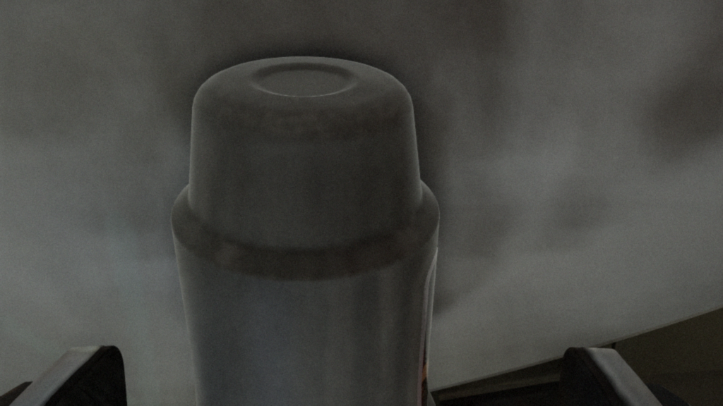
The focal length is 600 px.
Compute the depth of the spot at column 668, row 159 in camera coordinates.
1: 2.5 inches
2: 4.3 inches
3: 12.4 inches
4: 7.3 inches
2

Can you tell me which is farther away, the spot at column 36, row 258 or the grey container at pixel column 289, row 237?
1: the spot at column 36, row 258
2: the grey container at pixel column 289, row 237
1

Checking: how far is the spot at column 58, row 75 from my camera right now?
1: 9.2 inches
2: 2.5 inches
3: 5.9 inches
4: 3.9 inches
4

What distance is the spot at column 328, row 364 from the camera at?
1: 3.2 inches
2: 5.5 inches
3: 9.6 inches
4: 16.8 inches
1

